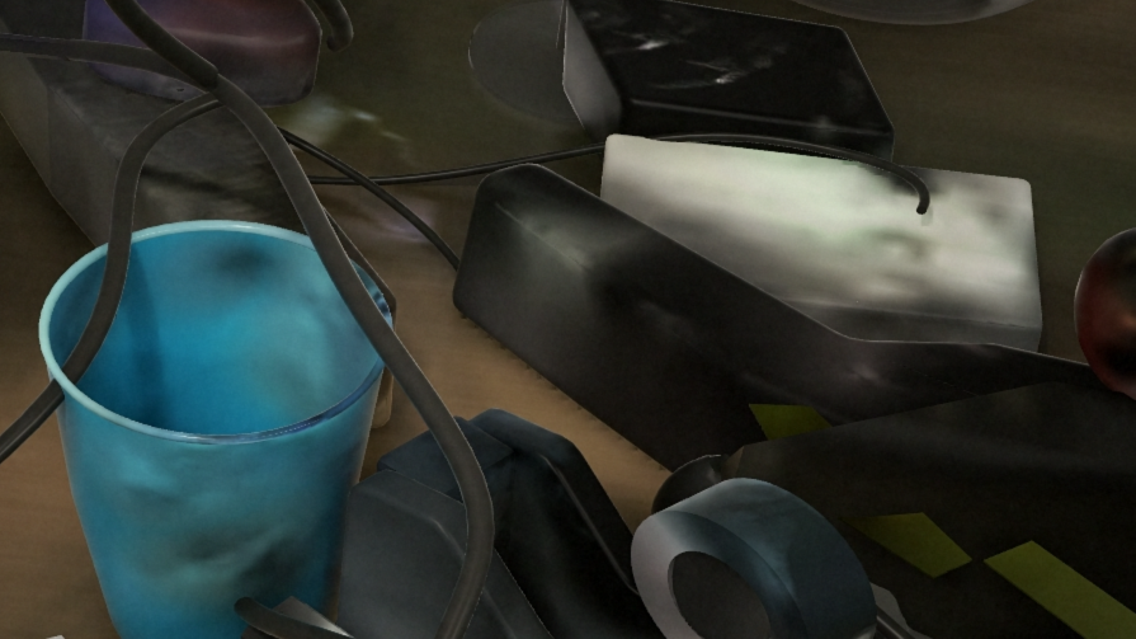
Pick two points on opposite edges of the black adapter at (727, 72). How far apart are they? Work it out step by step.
Actual span ≈ 9.2 cm
Edges: (563, 63), (870, 81)
Apparent span = √((870 − 563)² + (81 − 63)²) = 308 px
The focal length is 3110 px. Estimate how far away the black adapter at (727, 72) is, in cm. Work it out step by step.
Depth = focal length × actual span / apparent span = 3110 × 9.2 / 308 = 92.9 cm
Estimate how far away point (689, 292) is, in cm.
79.5
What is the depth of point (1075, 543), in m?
0.72
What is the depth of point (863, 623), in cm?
63.9
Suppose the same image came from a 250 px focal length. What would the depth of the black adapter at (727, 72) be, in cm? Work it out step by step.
Depth = focal length × actual span / apparent span = 250 × 9.2 / 308 = 7.5 cm
